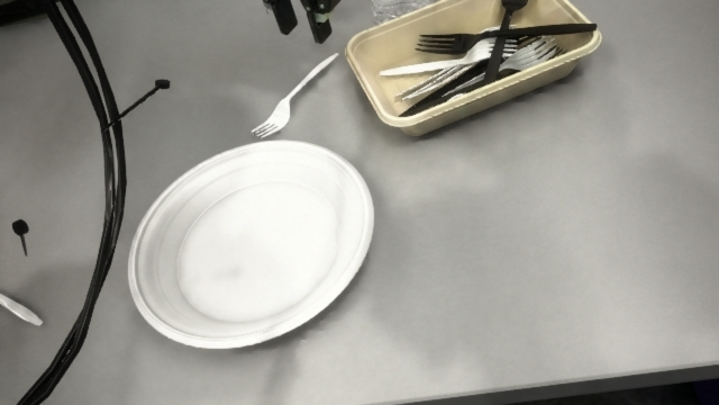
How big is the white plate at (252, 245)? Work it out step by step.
Physical span ≈ 22.2 cm
Edges: (134, 302), (367, 185)
Apparent span = √((367 − 134)² + (302 − 185)²) = 261 px
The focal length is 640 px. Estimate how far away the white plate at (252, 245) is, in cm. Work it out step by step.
Depth = focal length × physical span / apparent span = 640 × 22.2 / 261 = 54.4 cm
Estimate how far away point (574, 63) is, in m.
0.612
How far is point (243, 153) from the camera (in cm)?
63.7
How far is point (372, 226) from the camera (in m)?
0.544
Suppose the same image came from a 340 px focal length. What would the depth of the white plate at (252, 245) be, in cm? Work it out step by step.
Depth = focal length × physical span / apparent span = 340 × 22.2 / 261 = 28.9 cm
